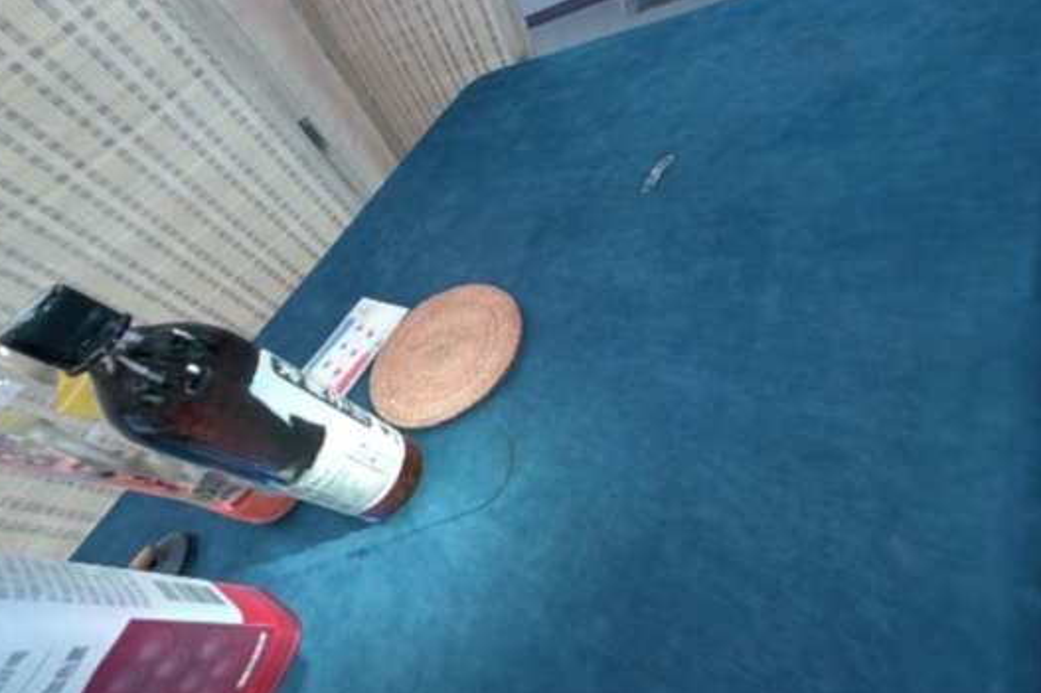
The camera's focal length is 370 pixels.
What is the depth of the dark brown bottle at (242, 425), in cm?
18.4
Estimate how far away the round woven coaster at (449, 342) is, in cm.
32.2
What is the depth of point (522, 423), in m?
0.268
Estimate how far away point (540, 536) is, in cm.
22.3
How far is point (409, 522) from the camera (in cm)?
26.4
